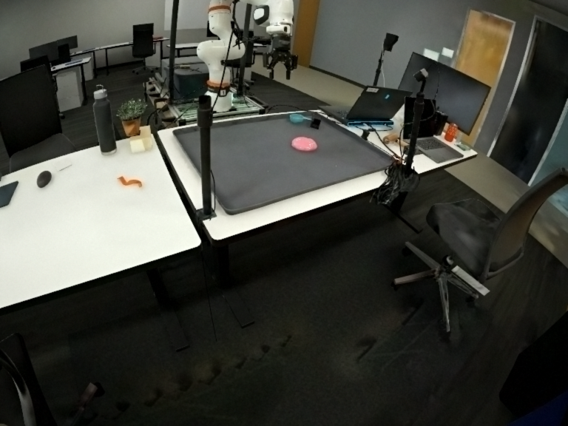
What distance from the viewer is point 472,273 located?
3.477 ft

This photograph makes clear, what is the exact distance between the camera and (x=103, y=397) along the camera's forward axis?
832mm

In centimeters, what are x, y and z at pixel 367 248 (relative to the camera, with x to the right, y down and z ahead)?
(56.4, 24.3, 179.0)

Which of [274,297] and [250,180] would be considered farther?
[274,297]

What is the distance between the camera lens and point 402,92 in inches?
52.52

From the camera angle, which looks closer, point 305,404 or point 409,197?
point 305,404

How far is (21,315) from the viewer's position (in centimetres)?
97.7

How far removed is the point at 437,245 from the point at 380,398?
1315 millimetres

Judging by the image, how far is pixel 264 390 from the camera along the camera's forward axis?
102.1 cm

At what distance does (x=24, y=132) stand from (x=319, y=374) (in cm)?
241.1

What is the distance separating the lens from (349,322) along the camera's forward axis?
1.341 metres

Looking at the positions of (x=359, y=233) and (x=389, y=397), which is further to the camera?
(x=359, y=233)

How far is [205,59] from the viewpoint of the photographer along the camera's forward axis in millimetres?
1172

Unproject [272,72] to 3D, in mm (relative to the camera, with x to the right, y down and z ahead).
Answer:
(-43, -525, 934)

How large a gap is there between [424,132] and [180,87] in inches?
58.32

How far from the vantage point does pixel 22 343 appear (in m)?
0.515

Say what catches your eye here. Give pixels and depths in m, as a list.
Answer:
- cream box (135, 141): 0.946 m
- black bottle (105, 109): 0.822 m
- black laptop (370, 103): 1.346 m
- potted plant (129, 120): 0.901 m

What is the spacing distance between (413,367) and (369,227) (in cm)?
107.5
